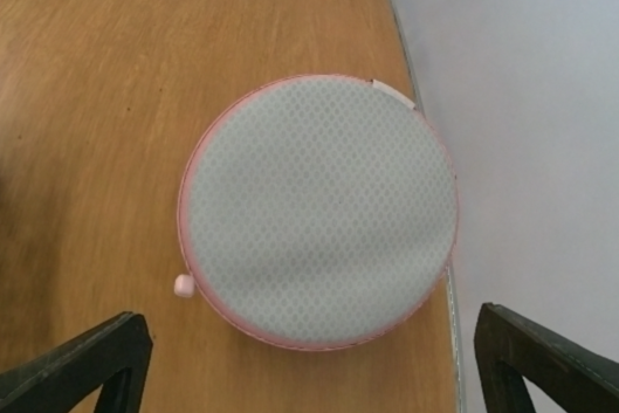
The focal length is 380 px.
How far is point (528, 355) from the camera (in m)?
0.071
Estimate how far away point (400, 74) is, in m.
0.508
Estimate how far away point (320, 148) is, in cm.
19.2
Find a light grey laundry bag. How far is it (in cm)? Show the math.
Position in the image: (298, 250)
Endpoints: (314, 350), (322, 73)
Size in pixels = √((322 − 314)² + (350 − 73)²) = 277 px
Physical size ≈ 14.8 cm
Depth = focal length × physical size ÷ size in pixels = 380 × 14.8 ÷ 277 = 20.3 cm
